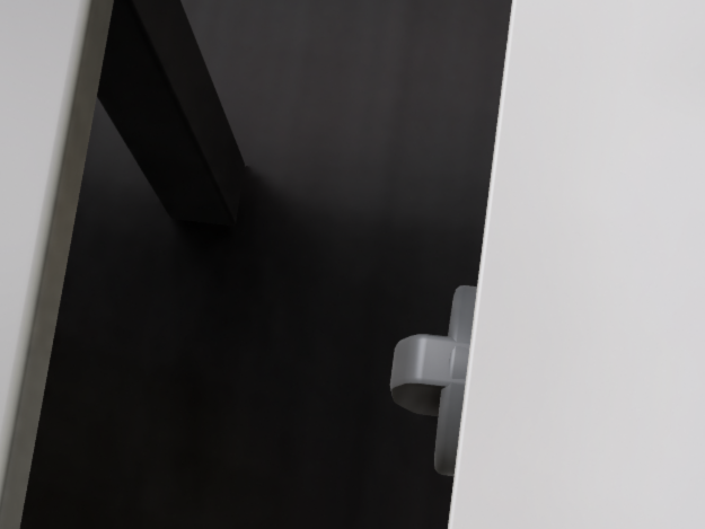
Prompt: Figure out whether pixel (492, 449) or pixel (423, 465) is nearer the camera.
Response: pixel (492, 449)

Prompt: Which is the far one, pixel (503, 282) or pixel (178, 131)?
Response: pixel (178, 131)

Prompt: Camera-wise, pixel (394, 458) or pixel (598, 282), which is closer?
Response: pixel (598, 282)

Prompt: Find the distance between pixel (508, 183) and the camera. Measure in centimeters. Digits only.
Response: 27.8

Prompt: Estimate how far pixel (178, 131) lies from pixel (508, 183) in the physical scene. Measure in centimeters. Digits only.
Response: 44.6

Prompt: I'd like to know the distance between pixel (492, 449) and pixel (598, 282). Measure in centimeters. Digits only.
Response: 3.4

